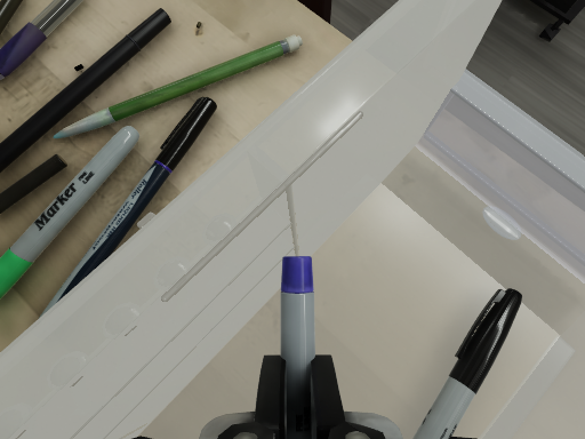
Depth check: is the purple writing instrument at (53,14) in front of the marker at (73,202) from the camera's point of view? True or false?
false

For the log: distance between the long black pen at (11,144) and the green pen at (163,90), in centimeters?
Just about 8.5 centimeters.

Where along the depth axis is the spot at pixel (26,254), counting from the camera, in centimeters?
18.8 centimeters from the camera.

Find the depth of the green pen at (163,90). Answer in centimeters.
About 21.3 centimeters.

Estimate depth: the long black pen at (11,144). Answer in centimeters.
I'd say 20.3 centimeters.

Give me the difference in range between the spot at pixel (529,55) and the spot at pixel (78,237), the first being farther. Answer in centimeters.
Around 110.5 centimeters, I think.

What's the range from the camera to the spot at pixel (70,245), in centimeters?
The camera is 19.9 centimeters from the spot at pixel (70,245).

